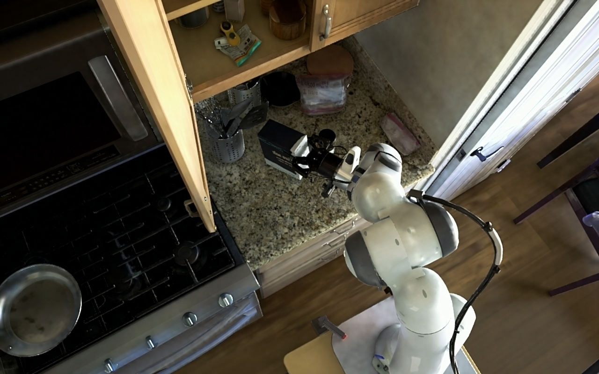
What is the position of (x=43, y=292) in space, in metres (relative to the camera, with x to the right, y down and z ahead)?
(-0.788, 0.327, 1.402)

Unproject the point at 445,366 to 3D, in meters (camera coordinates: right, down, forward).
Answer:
(0.324, 0.397, 1.007)

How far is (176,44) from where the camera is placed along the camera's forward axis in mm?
1197

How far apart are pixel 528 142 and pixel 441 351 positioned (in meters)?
2.22

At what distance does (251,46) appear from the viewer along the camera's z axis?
117.2cm

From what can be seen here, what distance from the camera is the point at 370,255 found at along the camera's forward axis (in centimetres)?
83.7

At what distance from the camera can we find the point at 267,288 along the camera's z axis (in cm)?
201.7

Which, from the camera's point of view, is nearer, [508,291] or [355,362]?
[355,362]

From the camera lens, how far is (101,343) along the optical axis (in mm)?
1364

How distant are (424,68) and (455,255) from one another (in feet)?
4.42

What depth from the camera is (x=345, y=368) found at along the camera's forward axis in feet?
4.38

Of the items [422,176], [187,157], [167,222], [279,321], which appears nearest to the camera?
[187,157]

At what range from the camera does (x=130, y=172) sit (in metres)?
1.57

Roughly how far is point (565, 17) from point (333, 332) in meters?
1.02

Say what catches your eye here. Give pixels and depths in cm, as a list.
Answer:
- stove grate [150,267]: 145.1 cm
- silver pan [50,306]: 138.7 cm
- white door [532,90]: 137.9 cm

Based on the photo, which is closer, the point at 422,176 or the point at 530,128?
the point at 422,176

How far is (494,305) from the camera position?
2378 millimetres

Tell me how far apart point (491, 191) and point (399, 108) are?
1271 mm
